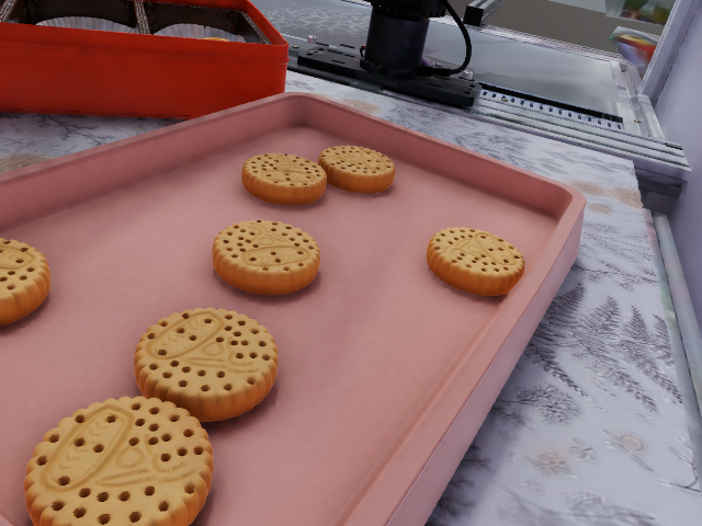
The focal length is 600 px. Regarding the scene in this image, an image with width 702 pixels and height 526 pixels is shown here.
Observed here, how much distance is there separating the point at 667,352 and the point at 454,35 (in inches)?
29.94

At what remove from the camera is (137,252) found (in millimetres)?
272

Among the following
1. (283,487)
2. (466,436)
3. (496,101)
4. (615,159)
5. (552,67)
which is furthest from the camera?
(552,67)

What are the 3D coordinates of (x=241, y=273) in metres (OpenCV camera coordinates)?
(-0.047, 0.004, 0.254)

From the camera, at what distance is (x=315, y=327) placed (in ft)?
0.81

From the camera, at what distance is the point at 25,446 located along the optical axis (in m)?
0.18

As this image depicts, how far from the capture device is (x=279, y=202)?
331mm

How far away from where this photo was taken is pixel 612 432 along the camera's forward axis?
0.819ft

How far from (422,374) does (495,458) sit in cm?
4.2

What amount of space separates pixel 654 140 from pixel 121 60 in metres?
0.53

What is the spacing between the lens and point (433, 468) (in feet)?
0.60

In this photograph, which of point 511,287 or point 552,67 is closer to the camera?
point 511,287

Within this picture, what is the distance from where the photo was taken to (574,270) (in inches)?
14.33

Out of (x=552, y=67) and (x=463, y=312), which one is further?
(x=552, y=67)

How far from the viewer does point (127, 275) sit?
25.6cm

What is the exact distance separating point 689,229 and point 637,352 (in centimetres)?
27.3

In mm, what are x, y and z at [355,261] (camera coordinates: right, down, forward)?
(2, -1, 296)
